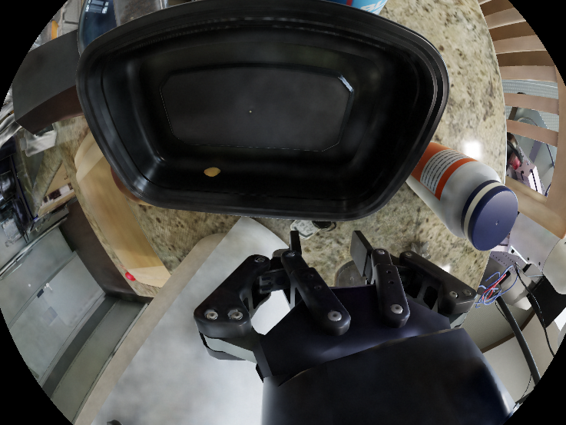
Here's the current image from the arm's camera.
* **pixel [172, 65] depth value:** 10.4 centimetres
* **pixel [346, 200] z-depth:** 17.2 centimetres
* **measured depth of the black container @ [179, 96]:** 12.2 centimetres
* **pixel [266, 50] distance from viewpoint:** 9.9 centimetres
